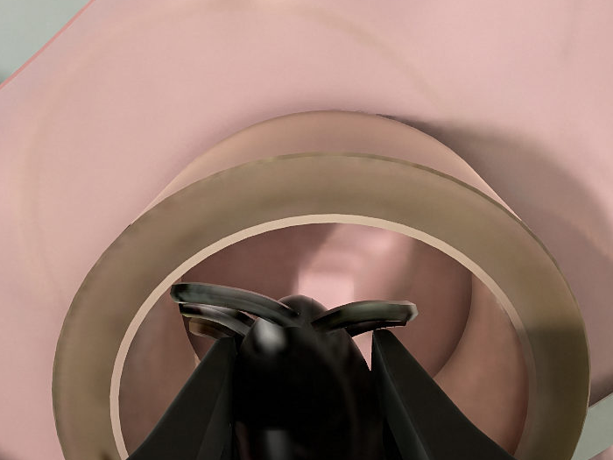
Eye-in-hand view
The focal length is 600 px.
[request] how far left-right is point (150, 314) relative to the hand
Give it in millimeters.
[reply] Laterally, point (150, 314) lies away from the gripper tips by 29 mm left.
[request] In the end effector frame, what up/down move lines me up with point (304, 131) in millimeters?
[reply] In the tool frame, the up-or-down offset from the tool line to point (304, 131) is 35 mm up.
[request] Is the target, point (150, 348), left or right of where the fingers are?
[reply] To grasp point (150, 348), the jaws have to slide left.
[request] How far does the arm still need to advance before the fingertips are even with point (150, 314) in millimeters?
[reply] The forward distance from the fingertips along the gripper's axis to point (150, 314) is 9 mm.
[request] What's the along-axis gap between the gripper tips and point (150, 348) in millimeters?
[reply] Moving straight along its axis, the tool tip reaches the level of point (150, 348) after 13 mm.
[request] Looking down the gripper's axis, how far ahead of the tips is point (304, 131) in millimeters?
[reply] Moving straight along its axis, the tool tip reaches the level of point (304, 131) after 23 mm.
